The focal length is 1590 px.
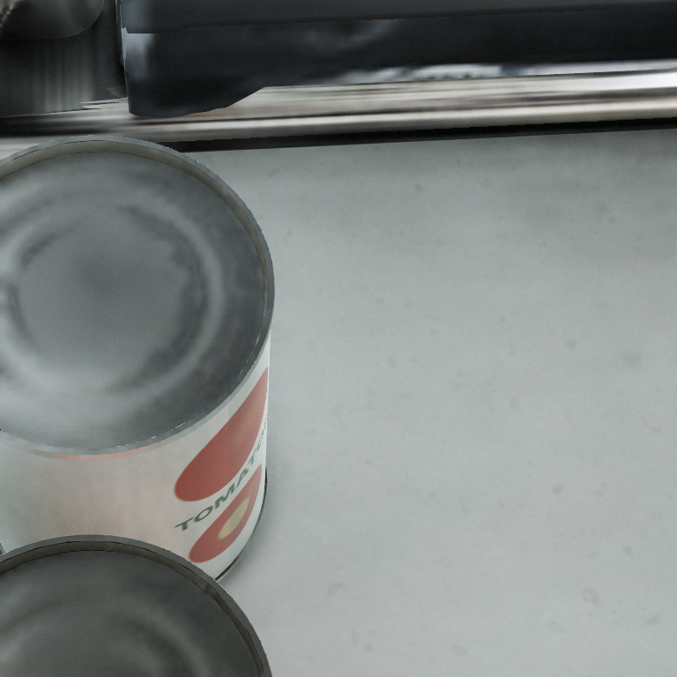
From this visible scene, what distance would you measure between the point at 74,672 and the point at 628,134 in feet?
0.87

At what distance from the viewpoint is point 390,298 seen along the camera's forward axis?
0.46 meters

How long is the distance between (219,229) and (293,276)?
120 millimetres

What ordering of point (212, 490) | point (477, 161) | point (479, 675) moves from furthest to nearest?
1. point (477, 161)
2. point (479, 675)
3. point (212, 490)

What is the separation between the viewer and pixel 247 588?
418 mm

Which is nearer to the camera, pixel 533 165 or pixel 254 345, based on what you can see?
pixel 254 345

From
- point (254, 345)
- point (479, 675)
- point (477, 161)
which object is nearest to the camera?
point (254, 345)

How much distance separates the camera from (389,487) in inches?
17.03

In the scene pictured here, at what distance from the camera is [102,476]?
324 mm

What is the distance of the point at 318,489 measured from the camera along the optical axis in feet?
1.41

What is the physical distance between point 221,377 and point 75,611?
56 millimetres

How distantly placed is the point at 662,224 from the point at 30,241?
0.700 feet

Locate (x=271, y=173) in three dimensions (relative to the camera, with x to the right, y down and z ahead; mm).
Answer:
(-20, -49, 475)

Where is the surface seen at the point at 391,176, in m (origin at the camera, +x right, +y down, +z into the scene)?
(0.016, -0.048, 0.477)

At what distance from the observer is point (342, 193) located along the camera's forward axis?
0.47m

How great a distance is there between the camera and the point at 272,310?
329 mm

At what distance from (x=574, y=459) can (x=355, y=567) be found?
6.9 centimetres

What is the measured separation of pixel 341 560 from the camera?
423 millimetres

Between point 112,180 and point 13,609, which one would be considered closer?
point 13,609

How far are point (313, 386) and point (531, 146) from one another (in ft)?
0.34

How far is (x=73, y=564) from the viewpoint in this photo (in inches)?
12.10

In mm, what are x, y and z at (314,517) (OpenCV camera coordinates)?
(-7, 48, 427)
